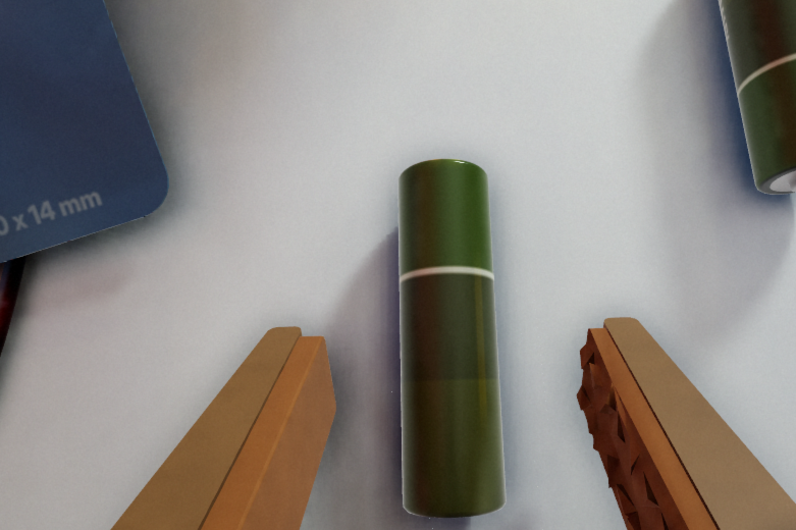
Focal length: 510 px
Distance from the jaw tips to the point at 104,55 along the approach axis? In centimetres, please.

That'd be 3.0cm.

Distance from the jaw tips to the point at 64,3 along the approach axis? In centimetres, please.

That'd be 3.3cm.

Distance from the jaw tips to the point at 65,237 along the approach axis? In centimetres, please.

That'd be 2.0cm.

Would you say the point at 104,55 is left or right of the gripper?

I'd say left.

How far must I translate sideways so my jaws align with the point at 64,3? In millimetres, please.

59mm to the left or so.

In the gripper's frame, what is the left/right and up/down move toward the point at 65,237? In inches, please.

Go 2.4in to the left and 0.4in up.

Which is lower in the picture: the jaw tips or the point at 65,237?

The jaw tips are lower in the picture.

